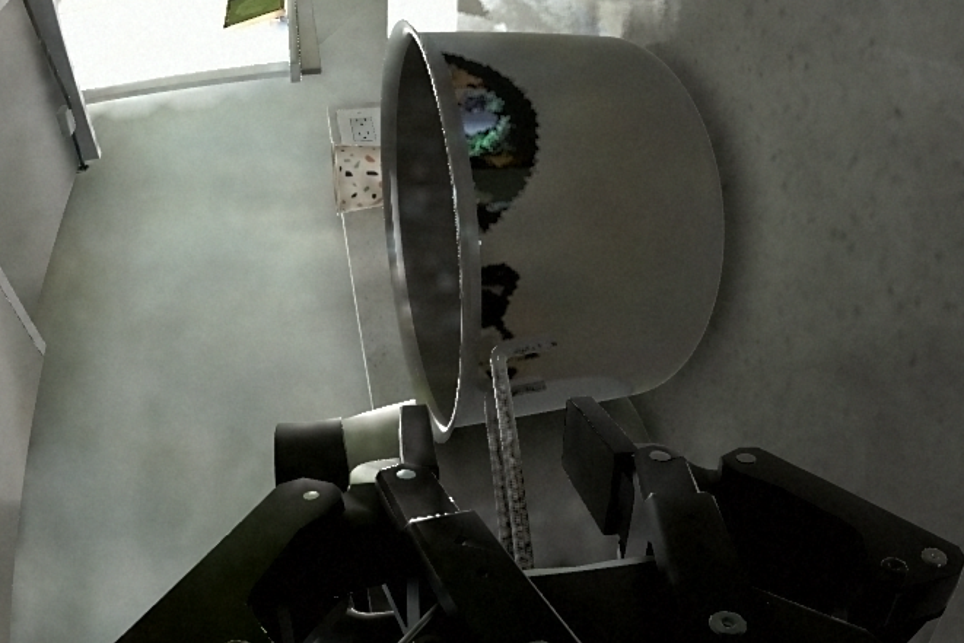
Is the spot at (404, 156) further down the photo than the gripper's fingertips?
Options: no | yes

no

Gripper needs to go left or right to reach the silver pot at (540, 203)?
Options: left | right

right

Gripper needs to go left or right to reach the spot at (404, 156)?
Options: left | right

left

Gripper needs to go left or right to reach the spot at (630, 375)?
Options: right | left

right

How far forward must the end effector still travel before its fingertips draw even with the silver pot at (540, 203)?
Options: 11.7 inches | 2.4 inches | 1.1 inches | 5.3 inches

1.1 inches

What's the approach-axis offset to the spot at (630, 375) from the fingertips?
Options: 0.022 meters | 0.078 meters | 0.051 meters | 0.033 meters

0.051 meters

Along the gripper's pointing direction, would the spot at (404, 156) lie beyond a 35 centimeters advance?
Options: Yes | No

No

